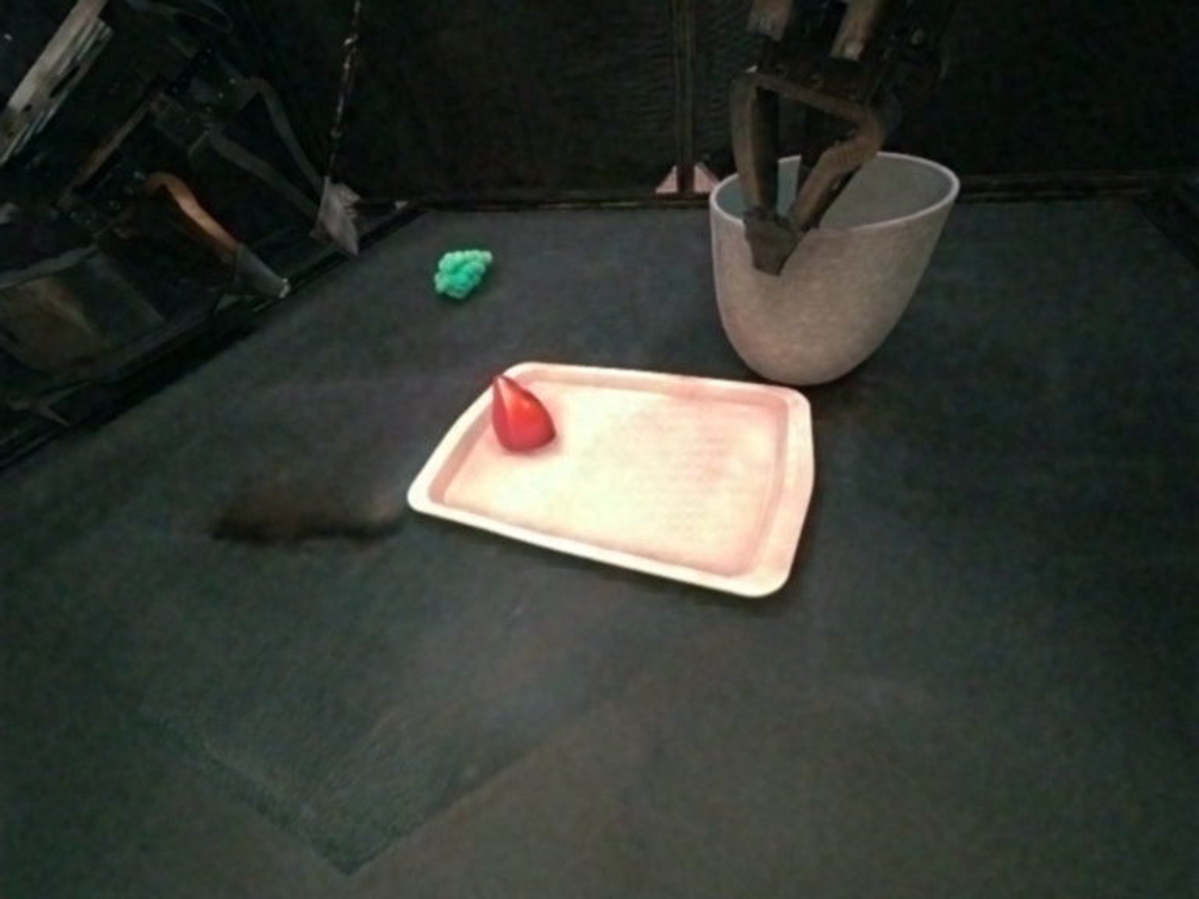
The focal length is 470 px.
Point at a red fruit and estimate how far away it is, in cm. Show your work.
Position in the image: (520, 411)
Endpoints: (523, 387), (523, 452)
Apparent size = 452 - 387 = 65 px
Physical size ≈ 4.2 cm
Distance from the camera = focal length × physical size / apparent size = 470 × 4.2 / 65 = 30.4 cm
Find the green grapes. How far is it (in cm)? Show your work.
Position in the image: (461, 281)
Endpoints: (455, 296), (468, 251)
Apparent size = √((468 - 455)² + (296 - 251)²) = 47 px
Physical size ≈ 5.0 cm
Distance from the camera = focal length × physical size / apparent size = 470 × 5.0 / 47 = 50.0 cm
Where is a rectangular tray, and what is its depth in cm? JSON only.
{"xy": [665, 479], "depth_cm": 27.1}
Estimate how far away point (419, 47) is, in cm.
60.0
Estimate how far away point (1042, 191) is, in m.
0.45
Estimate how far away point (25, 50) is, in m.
0.18
